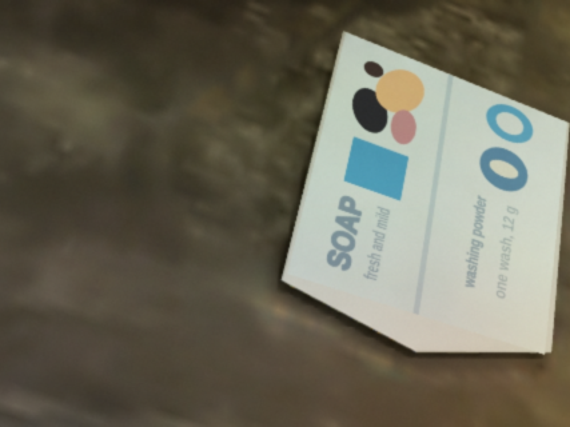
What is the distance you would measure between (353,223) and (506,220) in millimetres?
60

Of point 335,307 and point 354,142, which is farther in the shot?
point 354,142

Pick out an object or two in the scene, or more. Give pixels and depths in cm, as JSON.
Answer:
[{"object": "white printed sachet", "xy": [381, 219], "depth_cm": 26.7}]

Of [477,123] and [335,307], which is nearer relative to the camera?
[335,307]

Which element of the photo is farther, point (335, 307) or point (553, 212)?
point (553, 212)

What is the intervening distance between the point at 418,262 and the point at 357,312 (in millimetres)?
31

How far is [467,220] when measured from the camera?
27.7 cm

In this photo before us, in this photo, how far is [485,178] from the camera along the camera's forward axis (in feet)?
0.945

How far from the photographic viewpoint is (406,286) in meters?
0.257

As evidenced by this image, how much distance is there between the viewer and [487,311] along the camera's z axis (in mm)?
261

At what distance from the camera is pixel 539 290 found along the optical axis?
0.271 m

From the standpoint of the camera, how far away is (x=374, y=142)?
0.927 ft

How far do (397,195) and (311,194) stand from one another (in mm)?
32

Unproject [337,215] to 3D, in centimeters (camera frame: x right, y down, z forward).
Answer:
(1.8, 0.1, 26.4)

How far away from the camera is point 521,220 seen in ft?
0.929

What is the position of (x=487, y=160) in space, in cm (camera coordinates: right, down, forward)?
(7.7, -2.0, 29.2)

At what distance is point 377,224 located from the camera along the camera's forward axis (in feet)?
0.872
